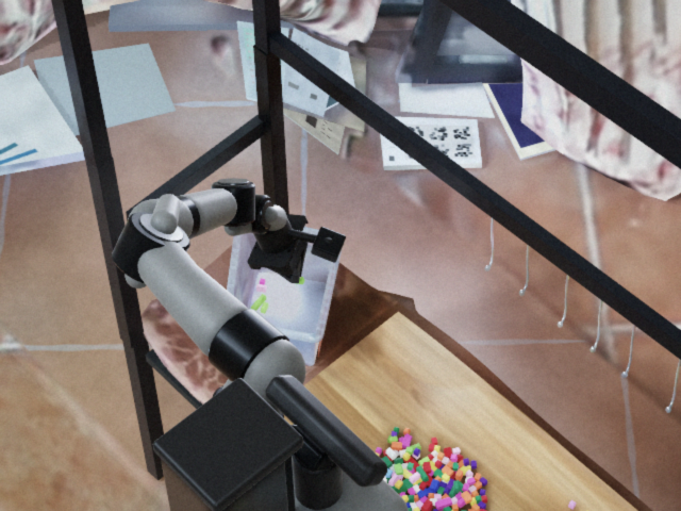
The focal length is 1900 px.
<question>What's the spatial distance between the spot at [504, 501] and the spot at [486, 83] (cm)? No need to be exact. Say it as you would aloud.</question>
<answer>One hundred thirty-two centimetres</answer>
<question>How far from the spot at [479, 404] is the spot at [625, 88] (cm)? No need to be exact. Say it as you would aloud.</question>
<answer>One hundred thirty-four centimetres</answer>
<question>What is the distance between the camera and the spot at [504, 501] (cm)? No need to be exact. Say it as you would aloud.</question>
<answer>Two hundred eighty-seven centimetres</answer>
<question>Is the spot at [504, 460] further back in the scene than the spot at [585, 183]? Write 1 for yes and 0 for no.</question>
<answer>0</answer>
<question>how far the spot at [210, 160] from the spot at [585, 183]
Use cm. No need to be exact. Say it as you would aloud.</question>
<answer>One hundred eleven centimetres</answer>
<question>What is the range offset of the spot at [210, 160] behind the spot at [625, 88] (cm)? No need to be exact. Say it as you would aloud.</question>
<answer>One hundred twenty-five centimetres</answer>
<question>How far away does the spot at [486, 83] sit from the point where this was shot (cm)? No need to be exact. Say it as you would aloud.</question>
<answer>Three hundred ninety-seven centimetres</answer>
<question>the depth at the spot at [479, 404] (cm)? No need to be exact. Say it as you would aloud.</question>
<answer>Two hundred ninety-eight centimetres</answer>
